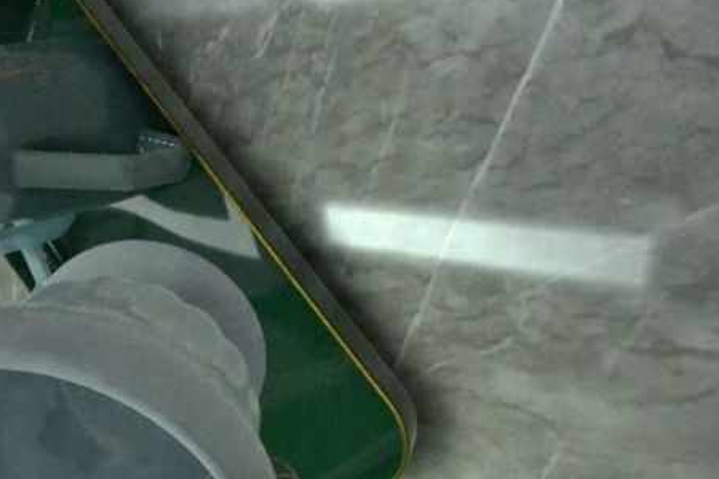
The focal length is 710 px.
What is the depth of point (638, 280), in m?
0.244
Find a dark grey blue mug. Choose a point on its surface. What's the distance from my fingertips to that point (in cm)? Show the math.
Where the fingertips would meet: at (253, 440), depth ≈ 14.0 cm
Dark grey blue mug: at (96, 138), depth ≈ 32.1 cm
Ahead = object depth − fingertip depth = 32.1 − 14.0 = 18.1 cm
Right of the fingertips ≈ -7.7 cm
Down from the fingertips ≈ -11.1 cm
Straight-line distance = √(ahead² + right² + down²) = √(18.1² + (-7.7)² + (-11.1)²) = 22.6 cm
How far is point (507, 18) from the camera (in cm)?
24.0
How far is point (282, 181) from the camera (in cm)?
32.4
